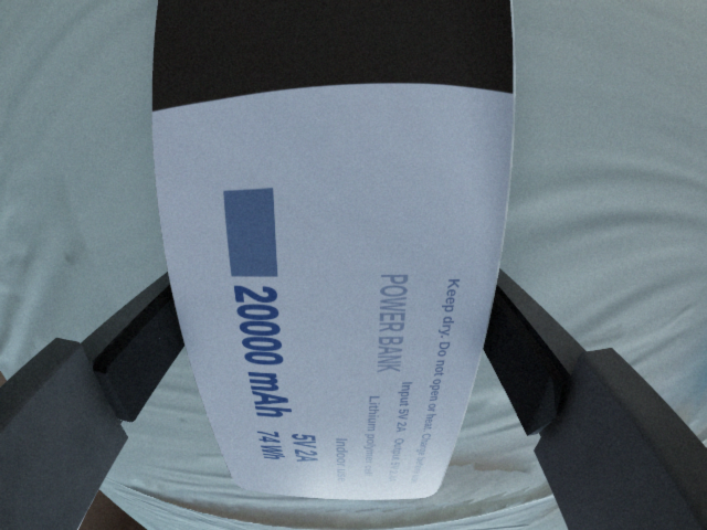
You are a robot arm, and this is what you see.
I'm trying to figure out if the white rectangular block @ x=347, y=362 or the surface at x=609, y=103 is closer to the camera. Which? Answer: The white rectangular block @ x=347, y=362
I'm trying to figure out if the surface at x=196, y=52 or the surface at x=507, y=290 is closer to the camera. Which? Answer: The surface at x=196, y=52
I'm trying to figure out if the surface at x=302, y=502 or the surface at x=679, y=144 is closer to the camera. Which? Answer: The surface at x=679, y=144
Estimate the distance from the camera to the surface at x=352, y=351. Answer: 2.4 inches
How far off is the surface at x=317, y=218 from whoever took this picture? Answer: 2.1 inches
